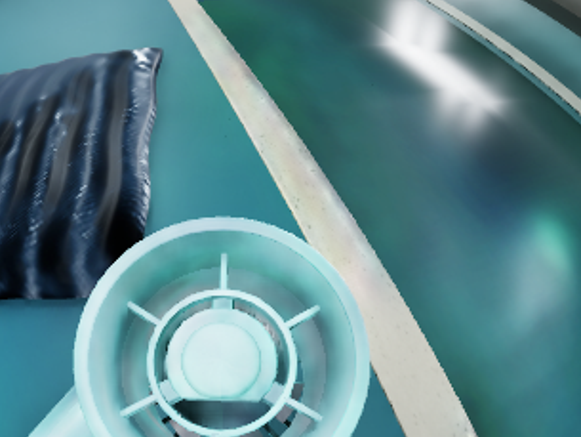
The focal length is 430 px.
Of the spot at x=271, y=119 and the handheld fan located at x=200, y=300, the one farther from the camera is the spot at x=271, y=119.
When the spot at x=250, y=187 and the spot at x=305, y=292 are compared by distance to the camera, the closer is the spot at x=305, y=292.
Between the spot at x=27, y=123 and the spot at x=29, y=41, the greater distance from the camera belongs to the spot at x=29, y=41.
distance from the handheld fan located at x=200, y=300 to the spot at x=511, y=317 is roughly 0.229 meters
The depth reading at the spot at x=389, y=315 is 0.237 meters.
